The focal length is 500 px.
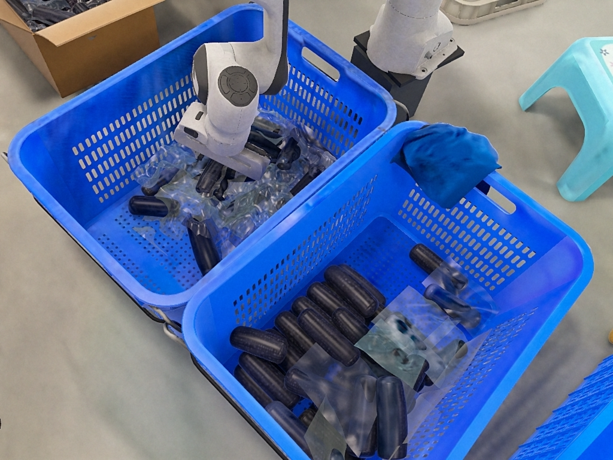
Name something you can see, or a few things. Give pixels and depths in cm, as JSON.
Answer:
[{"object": "blue crate", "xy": [157, 292], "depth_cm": 102.9}, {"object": "blue cloth", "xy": [466, 163], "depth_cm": 88.3}]

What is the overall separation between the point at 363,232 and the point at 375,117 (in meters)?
0.270

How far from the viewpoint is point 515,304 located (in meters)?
1.011

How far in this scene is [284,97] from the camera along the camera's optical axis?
1322 mm

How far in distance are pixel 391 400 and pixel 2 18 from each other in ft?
3.439

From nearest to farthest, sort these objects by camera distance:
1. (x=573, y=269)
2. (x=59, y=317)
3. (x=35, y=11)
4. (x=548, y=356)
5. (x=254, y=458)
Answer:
(x=573, y=269), (x=254, y=458), (x=59, y=317), (x=548, y=356), (x=35, y=11)

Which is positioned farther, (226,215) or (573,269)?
(226,215)

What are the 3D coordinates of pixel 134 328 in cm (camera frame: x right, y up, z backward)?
(-34.2, -19.6, -99.6)

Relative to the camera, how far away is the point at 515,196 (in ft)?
2.898

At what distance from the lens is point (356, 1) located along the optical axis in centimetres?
153.4

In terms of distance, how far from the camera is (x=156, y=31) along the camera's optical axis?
1289 millimetres

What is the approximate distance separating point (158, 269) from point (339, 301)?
0.386 metres

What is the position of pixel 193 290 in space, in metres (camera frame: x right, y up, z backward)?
(-0.166, -0.088, -0.736)

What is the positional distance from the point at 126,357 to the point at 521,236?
0.783 metres

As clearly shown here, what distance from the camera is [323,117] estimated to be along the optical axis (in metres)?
1.115

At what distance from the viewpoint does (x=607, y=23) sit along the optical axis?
1.614 m

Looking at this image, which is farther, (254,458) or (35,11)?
(35,11)

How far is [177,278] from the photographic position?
104.8 cm
